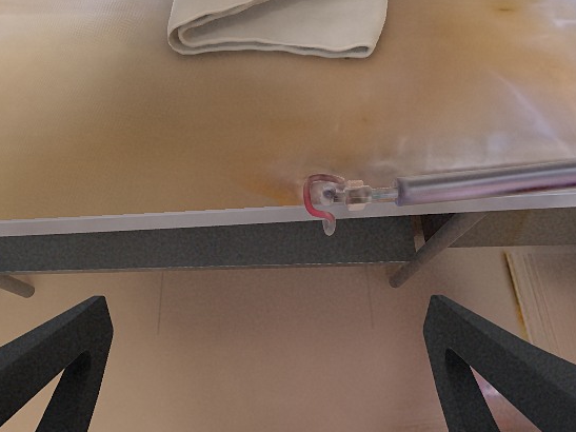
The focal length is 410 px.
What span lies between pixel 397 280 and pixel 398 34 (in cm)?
76.2

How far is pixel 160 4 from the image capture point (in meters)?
0.53

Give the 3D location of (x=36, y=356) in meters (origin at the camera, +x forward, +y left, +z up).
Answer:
(0.079, 0.049, -0.027)

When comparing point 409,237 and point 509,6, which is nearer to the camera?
point 509,6

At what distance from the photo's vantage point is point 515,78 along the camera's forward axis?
505 millimetres

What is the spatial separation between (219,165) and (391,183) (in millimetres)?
184

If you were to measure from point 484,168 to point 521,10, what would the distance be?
250mm

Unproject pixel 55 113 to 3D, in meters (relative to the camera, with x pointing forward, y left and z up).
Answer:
(0.464, 0.261, 0.115)

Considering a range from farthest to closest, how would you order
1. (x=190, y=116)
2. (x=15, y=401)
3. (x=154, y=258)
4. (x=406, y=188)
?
1. (x=154, y=258)
2. (x=190, y=116)
3. (x=406, y=188)
4. (x=15, y=401)

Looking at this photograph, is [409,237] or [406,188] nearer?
[406,188]

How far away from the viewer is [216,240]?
1.03 m

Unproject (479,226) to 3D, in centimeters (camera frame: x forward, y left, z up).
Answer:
(105.3, -48.1, -2.6)

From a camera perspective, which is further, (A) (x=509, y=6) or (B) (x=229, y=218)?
(A) (x=509, y=6)

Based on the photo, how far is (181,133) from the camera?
0.46 metres

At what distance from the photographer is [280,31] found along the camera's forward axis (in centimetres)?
49.8

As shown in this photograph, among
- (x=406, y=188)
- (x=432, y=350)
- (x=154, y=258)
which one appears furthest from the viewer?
(x=154, y=258)

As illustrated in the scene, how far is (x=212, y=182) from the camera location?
1.430 ft

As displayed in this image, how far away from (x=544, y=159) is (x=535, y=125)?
0.144 ft

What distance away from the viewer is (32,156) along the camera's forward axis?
44.1 centimetres

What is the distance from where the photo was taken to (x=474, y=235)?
111.0 centimetres

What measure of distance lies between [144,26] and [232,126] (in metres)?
0.19

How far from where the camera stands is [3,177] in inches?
16.92

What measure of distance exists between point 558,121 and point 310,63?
292 millimetres
